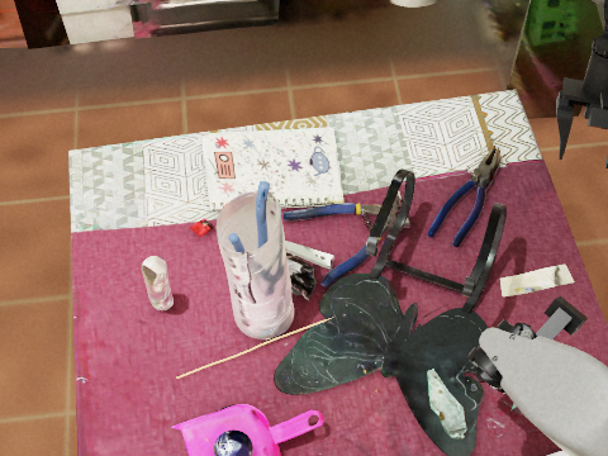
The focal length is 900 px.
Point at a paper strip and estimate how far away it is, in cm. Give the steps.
Position in the image: (564, 278)
Edge pixels: (501, 288), (569, 272)
Apparent size = √((569 − 501)² + (288 − 272)²) = 70 px
Real size ≈ 10.9 cm
Distance from the camera = focal length × real size / apparent size = 900 × 10.9 / 70 = 140.1 cm
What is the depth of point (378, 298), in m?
1.357
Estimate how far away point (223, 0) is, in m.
2.594
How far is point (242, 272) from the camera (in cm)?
116.2
